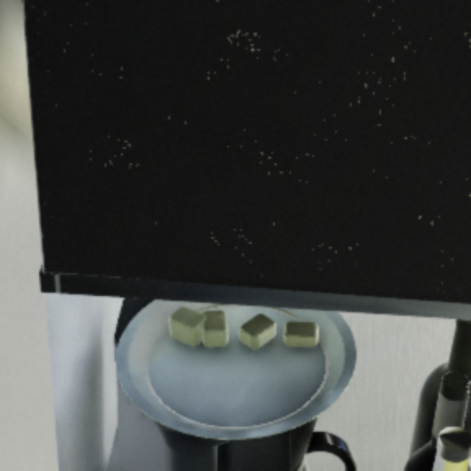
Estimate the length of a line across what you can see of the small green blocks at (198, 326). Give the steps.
Physical span: about 5.3 cm
Edges: (170, 326), (227, 326)
Span in the image = 227 - 170 = 57 px
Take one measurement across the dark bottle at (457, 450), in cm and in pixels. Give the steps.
Physical span: about 3.1 cm
Edges: (436, 447), (470, 452)
Span in the image = sqrt((470 - 436)^2 + (452 - 447)^2) = 34 px
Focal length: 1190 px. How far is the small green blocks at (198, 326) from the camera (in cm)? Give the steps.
Depth = focal length * physical span / span in the image = 1190 * 5.3 / 57 = 110.6 cm
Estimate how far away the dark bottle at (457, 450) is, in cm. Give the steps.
Depth = focal length * physical span / span in the image = 1190 * 3.1 / 34 = 108.5 cm
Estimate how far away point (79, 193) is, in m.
0.832
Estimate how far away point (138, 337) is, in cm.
108.1
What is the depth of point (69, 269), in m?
0.870
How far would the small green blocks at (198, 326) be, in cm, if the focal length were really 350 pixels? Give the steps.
Depth = focal length * physical span / span in the image = 350 * 5.3 / 57 = 32.5 cm
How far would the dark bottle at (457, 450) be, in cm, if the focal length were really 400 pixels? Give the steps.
Depth = focal length * physical span / span in the image = 400 * 3.1 / 34 = 36.5 cm
